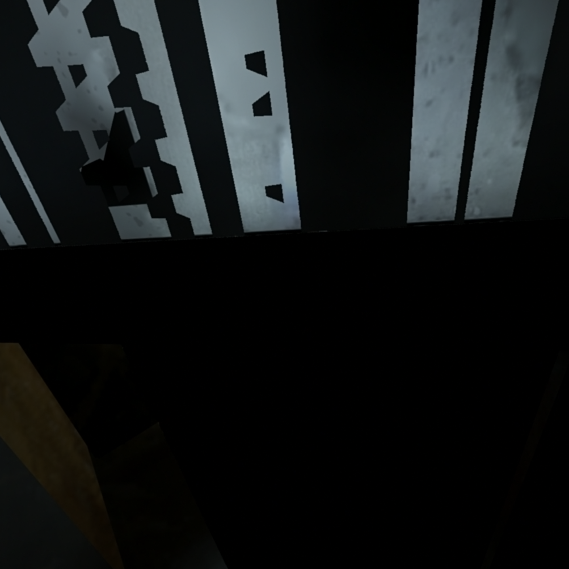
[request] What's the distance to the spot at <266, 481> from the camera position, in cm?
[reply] Roughly 58.5 centimetres
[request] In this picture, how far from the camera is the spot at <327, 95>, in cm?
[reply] Roughly 24.3 centimetres
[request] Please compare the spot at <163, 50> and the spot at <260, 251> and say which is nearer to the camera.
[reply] The spot at <163, 50>
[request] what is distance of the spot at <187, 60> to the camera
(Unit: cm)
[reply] Roughly 24.6 centimetres
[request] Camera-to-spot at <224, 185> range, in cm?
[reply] Roughly 28.9 centimetres
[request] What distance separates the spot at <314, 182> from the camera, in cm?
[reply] Roughly 27.6 centimetres
